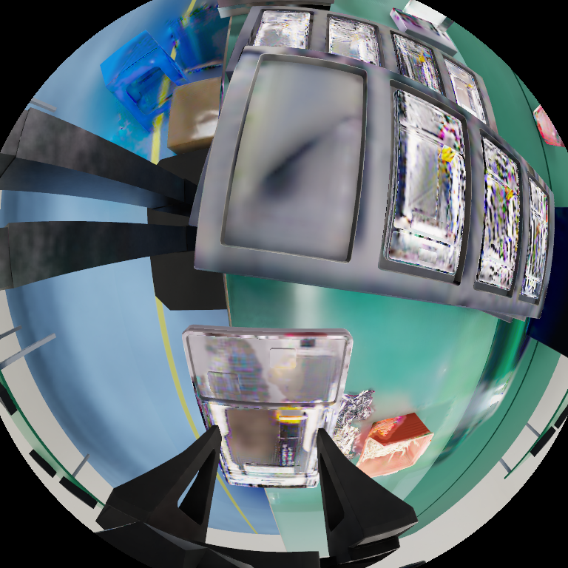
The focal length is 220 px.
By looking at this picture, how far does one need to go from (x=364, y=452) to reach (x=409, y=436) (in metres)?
0.084

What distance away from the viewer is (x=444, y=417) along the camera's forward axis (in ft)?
1.051

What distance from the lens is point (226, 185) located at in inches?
4.99

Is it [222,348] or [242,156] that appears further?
[242,156]

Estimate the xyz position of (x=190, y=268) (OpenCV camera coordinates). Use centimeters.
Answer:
(-34.2, -5.8, 73.7)

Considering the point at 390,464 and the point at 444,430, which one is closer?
the point at 390,464

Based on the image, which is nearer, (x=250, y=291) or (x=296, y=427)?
(x=296, y=427)

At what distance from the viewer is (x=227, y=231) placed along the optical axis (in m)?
0.142

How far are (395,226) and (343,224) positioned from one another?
0.039 meters

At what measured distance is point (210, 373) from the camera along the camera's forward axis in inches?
3.58

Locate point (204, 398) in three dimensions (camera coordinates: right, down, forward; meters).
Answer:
(-0.041, 0.059, 0.095)

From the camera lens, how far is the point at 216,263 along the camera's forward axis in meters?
0.137

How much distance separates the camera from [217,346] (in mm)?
88

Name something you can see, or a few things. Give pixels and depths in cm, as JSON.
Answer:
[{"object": "blue plastic crate", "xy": [128, 97], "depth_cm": 51.8}, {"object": "orange container", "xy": [419, 441], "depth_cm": 27.0}]

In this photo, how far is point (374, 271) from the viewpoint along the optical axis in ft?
0.455

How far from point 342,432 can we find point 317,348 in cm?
32.6

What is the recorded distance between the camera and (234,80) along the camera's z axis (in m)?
0.108

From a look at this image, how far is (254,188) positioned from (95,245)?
6.61 inches
